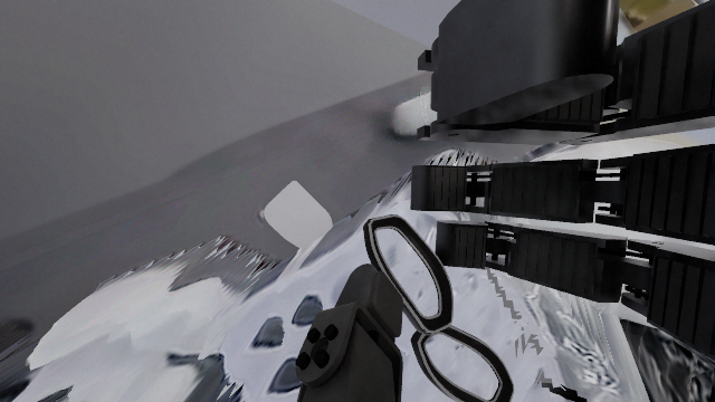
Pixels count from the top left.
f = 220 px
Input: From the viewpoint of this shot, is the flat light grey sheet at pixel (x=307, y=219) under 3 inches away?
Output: No.
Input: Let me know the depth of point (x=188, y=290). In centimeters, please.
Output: ~11.3 centimeters.
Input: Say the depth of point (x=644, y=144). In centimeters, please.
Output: ~22.8 centimeters.
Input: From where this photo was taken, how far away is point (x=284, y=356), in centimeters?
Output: ~11.2 centimeters.
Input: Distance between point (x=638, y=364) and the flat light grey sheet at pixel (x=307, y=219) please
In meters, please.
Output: ~0.294 meters.
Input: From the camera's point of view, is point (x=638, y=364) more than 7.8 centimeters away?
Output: Yes.
